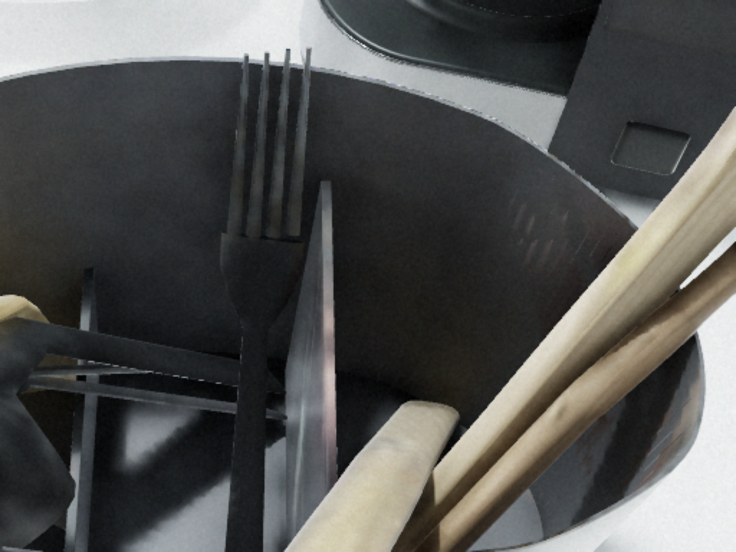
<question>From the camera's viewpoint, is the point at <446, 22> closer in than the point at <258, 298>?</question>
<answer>no</answer>
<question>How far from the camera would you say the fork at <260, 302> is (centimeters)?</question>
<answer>around 36.0 centimeters</answer>
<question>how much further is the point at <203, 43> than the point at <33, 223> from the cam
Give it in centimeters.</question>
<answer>around 15.8 centimeters</answer>
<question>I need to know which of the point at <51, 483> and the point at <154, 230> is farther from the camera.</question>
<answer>the point at <154, 230></answer>
